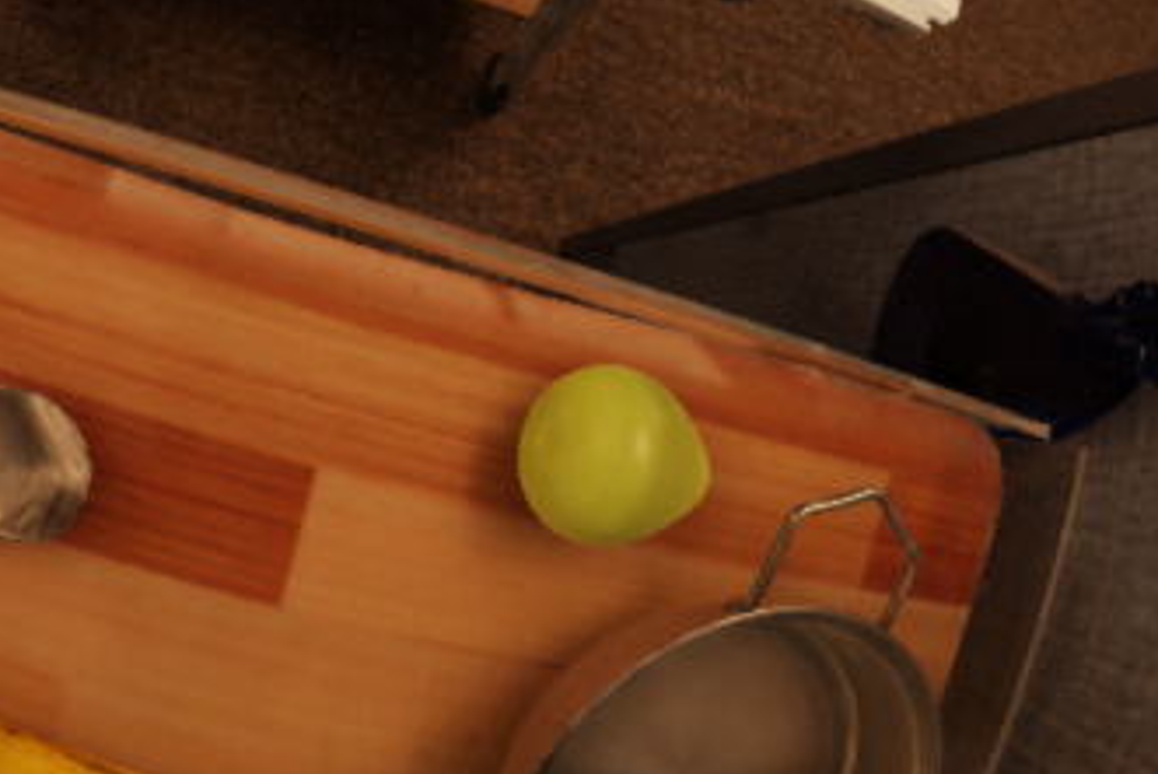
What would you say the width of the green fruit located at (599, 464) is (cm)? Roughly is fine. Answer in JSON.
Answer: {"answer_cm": 3}
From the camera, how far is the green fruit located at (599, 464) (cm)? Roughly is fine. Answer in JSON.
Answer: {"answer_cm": 15}
